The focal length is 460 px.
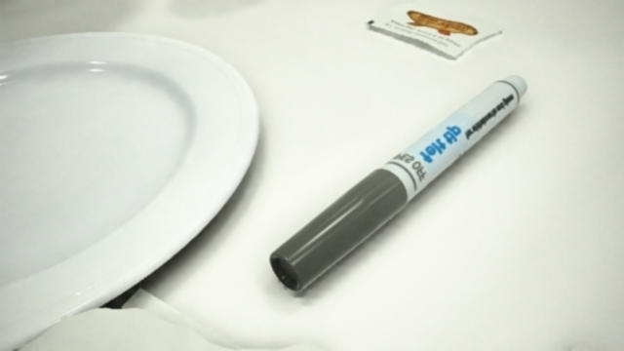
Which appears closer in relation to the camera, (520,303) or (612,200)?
(520,303)

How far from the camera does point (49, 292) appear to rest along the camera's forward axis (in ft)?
0.39

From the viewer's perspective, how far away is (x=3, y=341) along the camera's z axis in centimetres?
10.6

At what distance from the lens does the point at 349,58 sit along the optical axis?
233mm

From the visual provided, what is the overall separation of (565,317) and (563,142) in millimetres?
80

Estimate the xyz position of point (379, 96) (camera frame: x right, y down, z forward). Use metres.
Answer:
(0.030, -0.035, 0.205)

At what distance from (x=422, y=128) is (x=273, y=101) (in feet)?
0.22

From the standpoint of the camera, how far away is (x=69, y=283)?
120 millimetres

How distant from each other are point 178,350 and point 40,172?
10.3 centimetres

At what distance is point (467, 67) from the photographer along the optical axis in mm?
222

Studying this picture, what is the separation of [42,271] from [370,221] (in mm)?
92

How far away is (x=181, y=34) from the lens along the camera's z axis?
26.3 centimetres

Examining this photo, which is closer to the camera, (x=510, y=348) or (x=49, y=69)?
(x=510, y=348)

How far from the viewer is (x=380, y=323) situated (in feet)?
0.39

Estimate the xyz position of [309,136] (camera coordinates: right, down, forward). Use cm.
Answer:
(-0.1, -1.5, 18.3)

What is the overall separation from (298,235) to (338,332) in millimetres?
27

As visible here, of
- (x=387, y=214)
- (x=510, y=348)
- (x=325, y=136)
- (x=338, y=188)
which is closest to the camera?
(x=510, y=348)

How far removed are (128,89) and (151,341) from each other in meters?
0.14

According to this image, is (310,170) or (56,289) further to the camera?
(310,170)

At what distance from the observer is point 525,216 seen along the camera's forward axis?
146 mm

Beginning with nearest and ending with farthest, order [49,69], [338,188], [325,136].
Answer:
1. [338,188]
2. [325,136]
3. [49,69]

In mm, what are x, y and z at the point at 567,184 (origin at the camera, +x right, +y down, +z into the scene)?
(87, 3, 157)

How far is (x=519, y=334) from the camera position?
11.6cm
